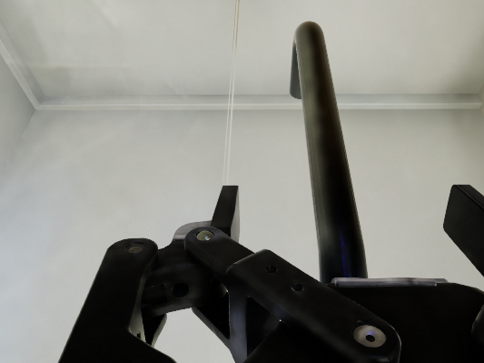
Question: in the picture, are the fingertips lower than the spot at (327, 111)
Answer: Yes

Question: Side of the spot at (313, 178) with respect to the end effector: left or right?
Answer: Left

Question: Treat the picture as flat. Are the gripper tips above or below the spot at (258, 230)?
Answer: Above

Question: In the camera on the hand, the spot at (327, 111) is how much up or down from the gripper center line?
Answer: 2.9 cm up

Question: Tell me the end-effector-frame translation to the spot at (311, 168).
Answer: 1.0 cm left, 0.7 cm up and 1.1 cm forward

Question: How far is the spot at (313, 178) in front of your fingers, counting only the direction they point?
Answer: Approximately 0.5 cm

